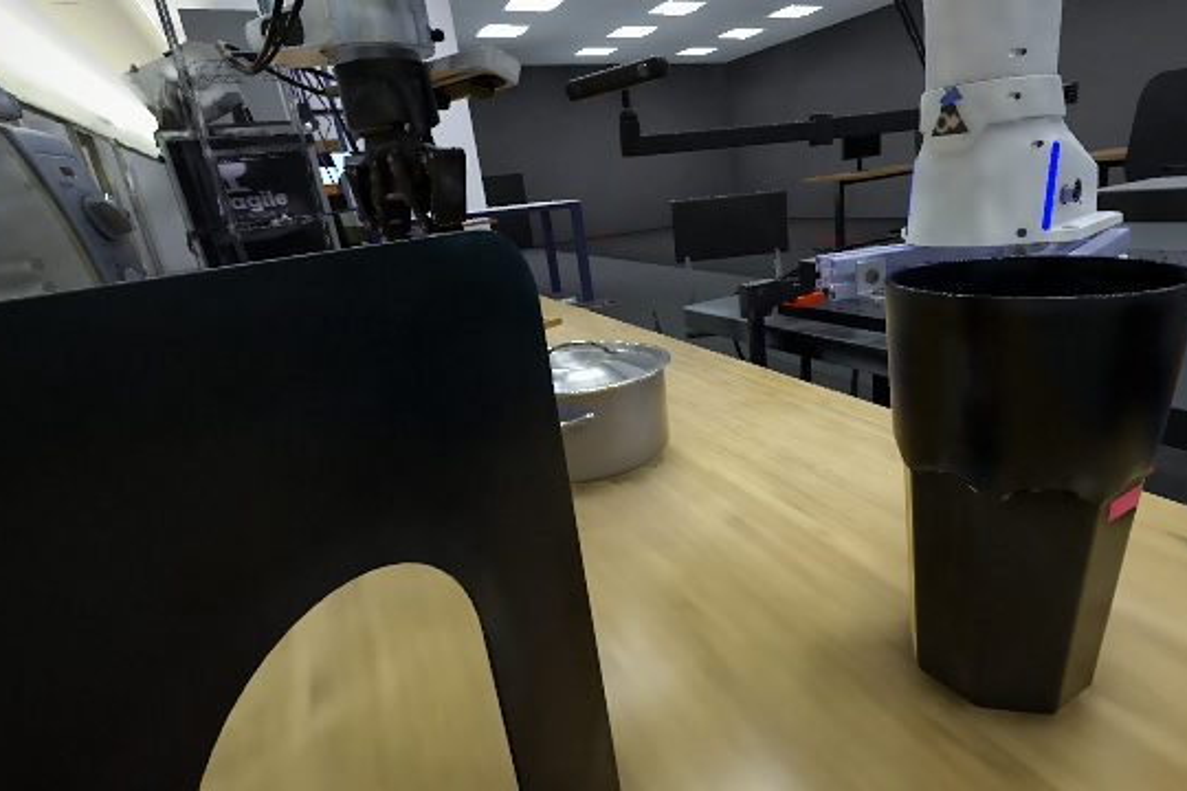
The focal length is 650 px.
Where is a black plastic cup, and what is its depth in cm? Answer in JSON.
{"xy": [988, 431], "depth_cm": 16.4}
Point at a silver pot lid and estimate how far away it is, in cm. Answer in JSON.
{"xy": [640, 359], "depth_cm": 41.1}
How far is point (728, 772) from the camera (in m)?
0.18
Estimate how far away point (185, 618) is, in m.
0.07
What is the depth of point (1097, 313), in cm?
14.5
